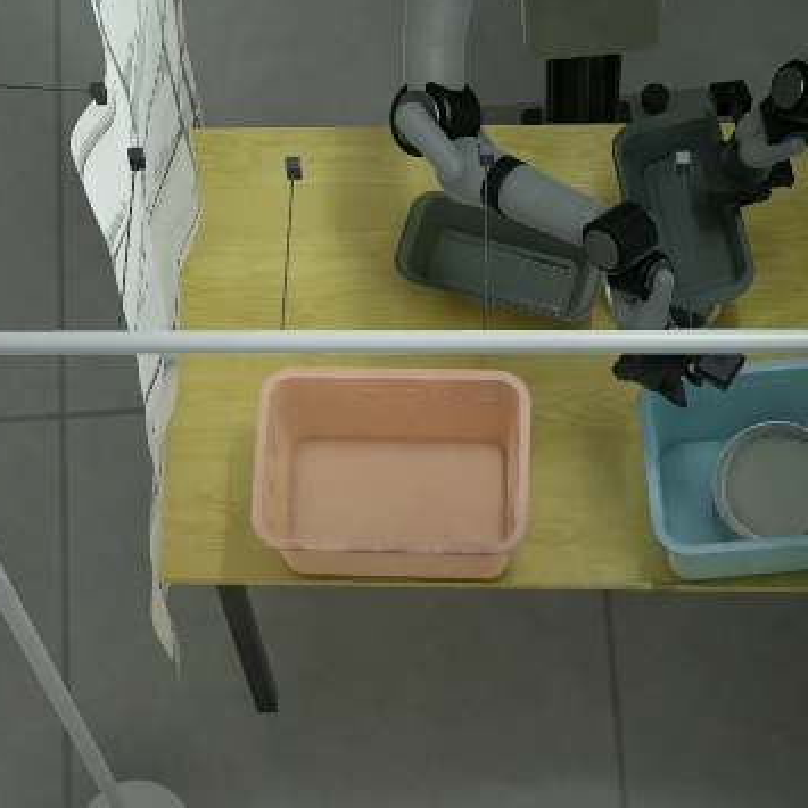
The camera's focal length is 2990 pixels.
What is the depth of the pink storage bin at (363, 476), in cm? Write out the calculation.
Real size ≈ 32.3 cm
Opposite edges: (252, 469), (529, 474)
Apparent size = √((529 − 252)² + (474 − 469)²) = 277 px
Distance = focal length × real size / apparent size = 2990 × 32.3 / 277 = 348.7 cm
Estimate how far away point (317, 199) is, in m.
3.844
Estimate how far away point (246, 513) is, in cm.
369.7
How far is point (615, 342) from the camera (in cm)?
254.0
